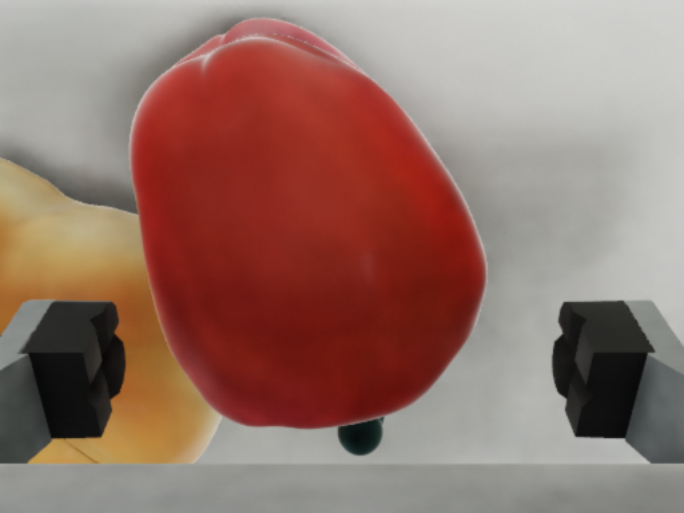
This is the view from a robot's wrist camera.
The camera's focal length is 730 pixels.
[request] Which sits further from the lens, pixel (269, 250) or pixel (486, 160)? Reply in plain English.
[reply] Pixel (486, 160) is farther.
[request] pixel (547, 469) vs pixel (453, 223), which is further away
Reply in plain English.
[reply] Pixel (453, 223) is further away.
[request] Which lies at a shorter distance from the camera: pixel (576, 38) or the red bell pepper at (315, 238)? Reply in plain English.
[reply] The red bell pepper at (315, 238) is closer to the camera.
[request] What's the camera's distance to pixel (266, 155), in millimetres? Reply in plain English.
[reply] 130mm.
